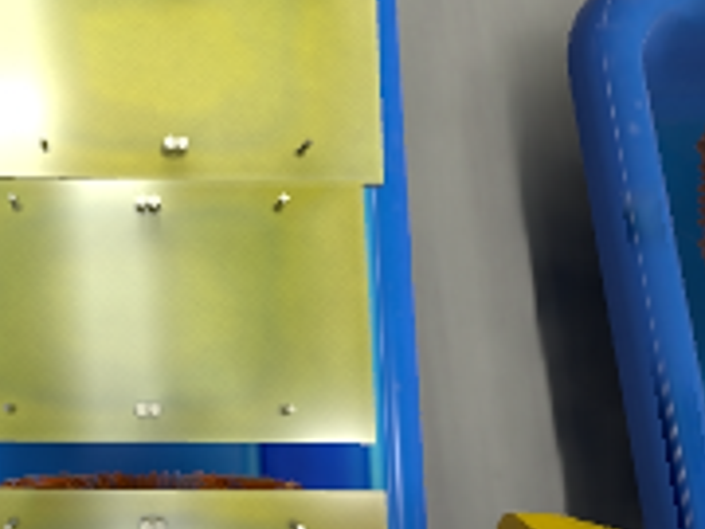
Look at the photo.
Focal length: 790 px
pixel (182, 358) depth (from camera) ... 9 cm
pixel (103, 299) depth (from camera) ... 9 cm
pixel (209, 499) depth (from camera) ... 8 cm
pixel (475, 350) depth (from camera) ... 16 cm
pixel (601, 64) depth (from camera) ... 14 cm
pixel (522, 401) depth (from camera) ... 16 cm
